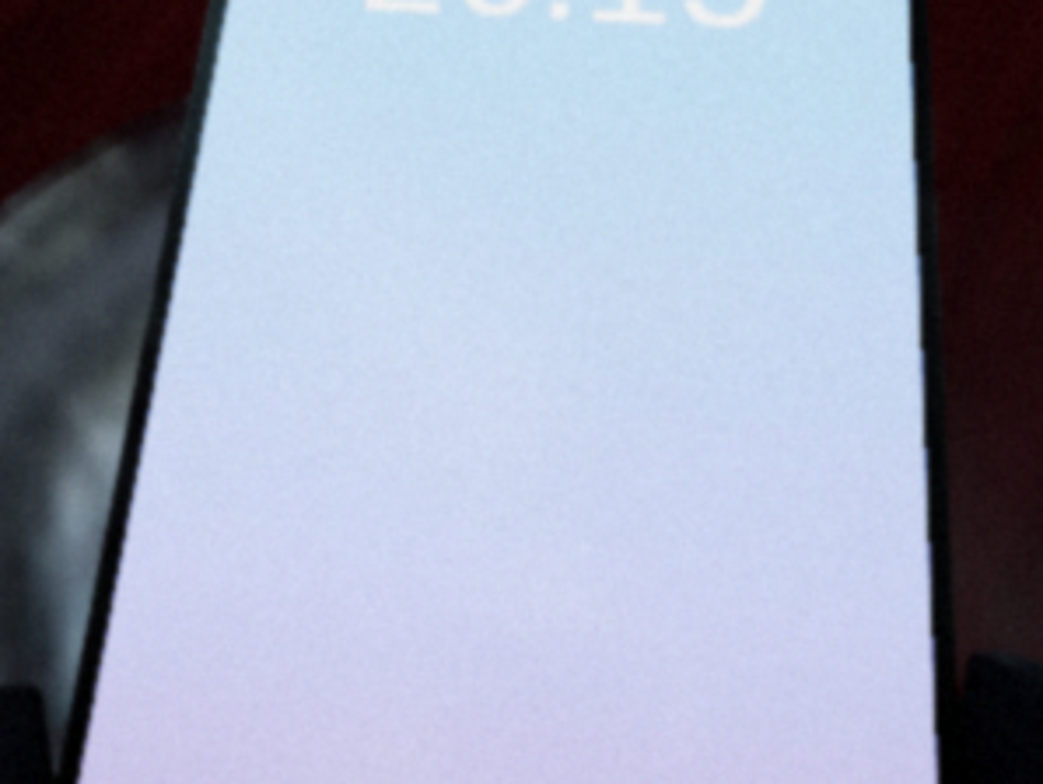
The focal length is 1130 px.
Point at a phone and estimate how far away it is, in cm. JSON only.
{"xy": [449, 232], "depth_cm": 11.0}
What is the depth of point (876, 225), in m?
0.108
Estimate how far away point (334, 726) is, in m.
0.096
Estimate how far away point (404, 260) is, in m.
0.109
